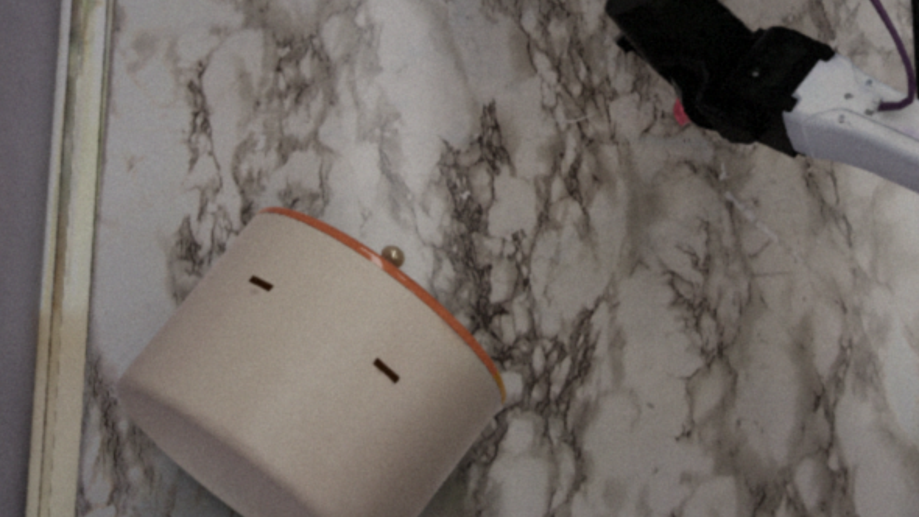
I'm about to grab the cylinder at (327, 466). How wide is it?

0.23 meters

